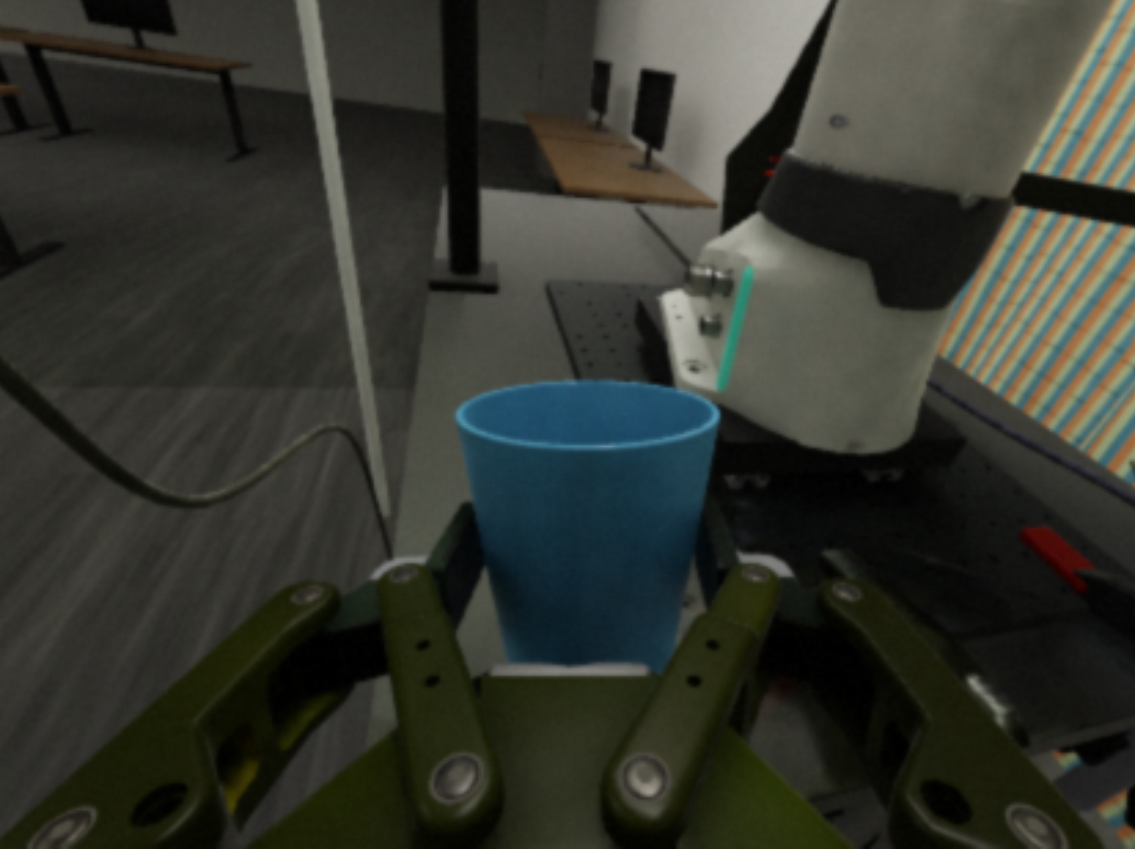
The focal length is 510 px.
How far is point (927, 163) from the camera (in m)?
0.22
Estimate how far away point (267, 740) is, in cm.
9.5
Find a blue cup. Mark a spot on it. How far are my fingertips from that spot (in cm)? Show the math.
Where the fingertips would meet: at (591, 518), depth ≈ 17.0 cm
Blue cup: at (614, 550), depth ≈ 12.7 cm
Ahead = object depth − fingertip depth = 12.7 − 17.0 = -4.3 cm
Right of the fingertips ≈ 0.8 cm
Down from the fingertips ≈ -0.1 cm
Distance = √(ahead² + right² + down²) = √((-4.3)² + 0.8² + (-0.1)²) = 4.4 cm
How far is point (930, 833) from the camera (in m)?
0.07
